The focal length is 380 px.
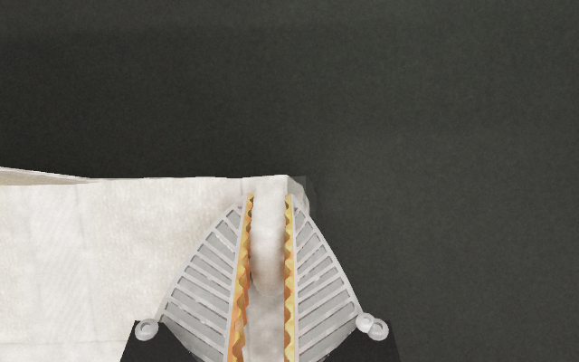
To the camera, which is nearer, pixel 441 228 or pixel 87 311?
pixel 87 311

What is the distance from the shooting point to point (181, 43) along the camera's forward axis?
0.778ft

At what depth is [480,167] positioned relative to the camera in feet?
0.772

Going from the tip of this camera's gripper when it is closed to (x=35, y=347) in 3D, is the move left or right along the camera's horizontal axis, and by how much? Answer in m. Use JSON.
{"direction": "left", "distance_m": 0.081}

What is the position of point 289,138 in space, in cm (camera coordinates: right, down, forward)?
(0.0, -2.7, 24.3)

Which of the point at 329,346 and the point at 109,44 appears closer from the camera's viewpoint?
the point at 329,346

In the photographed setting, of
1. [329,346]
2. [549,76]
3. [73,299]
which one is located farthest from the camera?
[549,76]

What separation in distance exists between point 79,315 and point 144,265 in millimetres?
31

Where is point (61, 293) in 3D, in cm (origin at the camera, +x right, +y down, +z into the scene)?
(-7.5, 3.7, 12.6)

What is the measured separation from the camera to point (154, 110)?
0.247m

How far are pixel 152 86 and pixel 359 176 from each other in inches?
5.67

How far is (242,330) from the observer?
88 millimetres

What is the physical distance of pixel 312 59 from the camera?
23.1 centimetres

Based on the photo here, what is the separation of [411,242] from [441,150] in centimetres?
6.2

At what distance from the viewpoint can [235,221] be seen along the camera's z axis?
104 mm

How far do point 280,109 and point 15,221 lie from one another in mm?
154

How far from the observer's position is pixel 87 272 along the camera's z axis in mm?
123

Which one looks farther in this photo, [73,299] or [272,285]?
[73,299]

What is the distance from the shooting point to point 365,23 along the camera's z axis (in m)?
0.224

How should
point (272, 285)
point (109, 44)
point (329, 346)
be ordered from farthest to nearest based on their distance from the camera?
point (109, 44)
point (272, 285)
point (329, 346)

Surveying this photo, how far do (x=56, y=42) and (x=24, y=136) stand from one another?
67 millimetres

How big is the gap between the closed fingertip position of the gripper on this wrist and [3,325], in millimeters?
99

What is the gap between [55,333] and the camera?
128 millimetres

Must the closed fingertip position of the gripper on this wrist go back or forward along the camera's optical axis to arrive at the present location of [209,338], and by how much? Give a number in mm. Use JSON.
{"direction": "back", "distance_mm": 30}

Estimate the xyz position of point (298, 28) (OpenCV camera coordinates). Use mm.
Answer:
(6, -91, 229)

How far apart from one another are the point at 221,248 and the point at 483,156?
0.640 ft

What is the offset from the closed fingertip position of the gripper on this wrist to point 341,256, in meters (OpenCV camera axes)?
(0.040, 0.036, 0.145)
